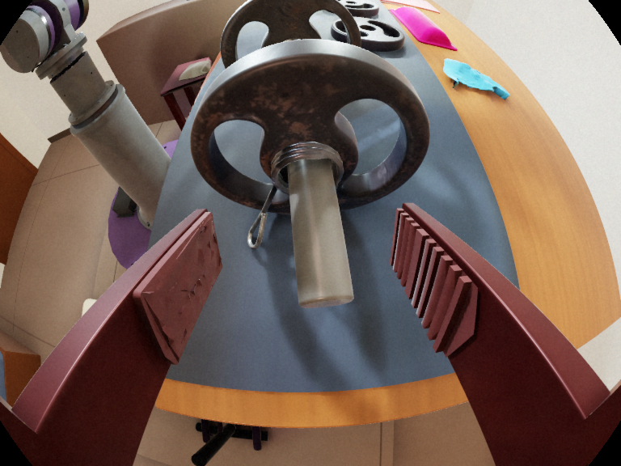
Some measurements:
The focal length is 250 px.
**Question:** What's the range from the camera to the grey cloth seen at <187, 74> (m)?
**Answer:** About 0.860m.

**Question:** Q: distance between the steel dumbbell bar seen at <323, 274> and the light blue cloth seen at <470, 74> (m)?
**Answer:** That's roughly 0.472m.

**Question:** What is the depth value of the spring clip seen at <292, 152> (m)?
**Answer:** I'd say 0.128m.

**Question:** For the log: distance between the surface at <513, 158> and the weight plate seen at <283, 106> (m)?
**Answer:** 0.336m

